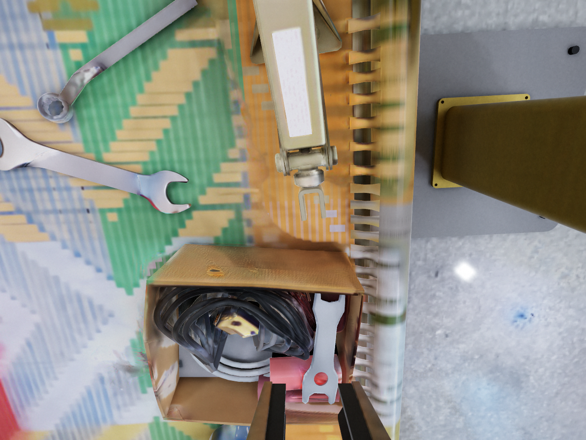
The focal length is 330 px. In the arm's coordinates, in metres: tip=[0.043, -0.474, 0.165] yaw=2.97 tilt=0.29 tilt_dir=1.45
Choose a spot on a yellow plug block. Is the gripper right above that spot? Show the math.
Yellow plug block: at (227, 319)
Going straight down, the gripper lands at: (303, 295)
Gap right in the picture ≈ -0.066 m
Gap up in the picture ≈ -0.018 m
Picture right, in the arm's axes = (cos(yaw), sin(yaw)) = (cos(2.97), sin(2.97)) = (-0.985, 0.171)
Picture up, in the arm's axes = (-sin(yaw), cos(yaw)) = (-0.171, -0.985)
Move = gap right * picture right + gap up * picture up = -0.066 * (-0.985, 0.171) + (-0.018) * (-0.171, -0.985) = (0.068, 0.006) m
New position = tip + move = (0.043, -0.474) + (0.068, 0.006) = (0.111, -0.468) m
Length of the move = sqrt(0.068^2 + 0.006^2) = 0.068 m
Lined up (within 0.02 m)? 0.068 >= 0.02, so no
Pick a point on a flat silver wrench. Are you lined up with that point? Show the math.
Flat silver wrench: at (332, 310)
Going straight down, the gripper lands at: (303, 295)
Gap right in the picture ≈ 0.027 m
Gap up in the picture ≈ -0.019 m
Picture right, in the arm's axes = (cos(yaw), sin(yaw)) = (cos(2.97), sin(2.97)) = (-0.985, 0.171)
Picture up, in the arm's axes = (-sin(yaw), cos(yaw)) = (-0.171, -0.985)
Move = gap right * picture right + gap up * picture up = 0.027 * (-0.985, 0.171) + (-0.019) * (-0.171, -0.985) = (-0.023, 0.023) m
New position = tip + move = (0.043, -0.474) + (-0.023, 0.023) = (0.020, -0.451) m
Length of the move = sqrt((-0.023)^2 + 0.023^2) = 0.033 m
Lined up (within 0.02 m)? 0.033 >= 0.02, so no
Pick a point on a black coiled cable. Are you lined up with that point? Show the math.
Black coiled cable: at (298, 338)
Going straight down, the gripper lands at: (303, 295)
Gap right in the picture ≈ -0.004 m
Gap up in the picture ≈ -0.037 m
Picture right, in the arm's axes = (cos(yaw), sin(yaw)) = (cos(2.97), sin(2.97)) = (-0.985, 0.171)
Picture up, in the arm's axes = (-sin(yaw), cos(yaw)) = (-0.171, -0.985)
Move = gap right * picture right + gap up * picture up = -0.004 * (-0.985, 0.171) + (-0.037) * (-0.171, -0.985) = (0.010, 0.036) m
New position = tip + move = (0.043, -0.474) + (0.010, 0.036) = (0.053, -0.438) m
Length of the move = sqrt(0.010^2 + 0.036^2) = 0.037 m
Lined up (within 0.02 m)? 0.037 >= 0.02, so no
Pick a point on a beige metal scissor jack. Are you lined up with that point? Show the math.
Beige metal scissor jack: at (298, 30)
Going straight down, the gripper lands at: (303, 295)
Gap right in the picture ≈ -0.008 m
Gap up in the picture ≈ 0.197 m
Picture right, in the arm's axes = (cos(yaw), sin(yaw)) = (cos(2.97), sin(2.97)) = (-0.985, 0.171)
Picture up, in the arm's axes = (-sin(yaw), cos(yaw)) = (-0.171, -0.985)
Move = gap right * picture right + gap up * picture up = -0.008 * (-0.985, 0.171) + 0.197 * (-0.171, -0.985) = (-0.026, -0.195) m
New position = tip + move = (0.043, -0.474) + (-0.026, -0.195) = (0.017, -0.669) m
Length of the move = sqrt((-0.026)^2 + (-0.195)^2) = 0.197 m
Lined up (within 0.02 m)? 0.197 >= 0.02, so no
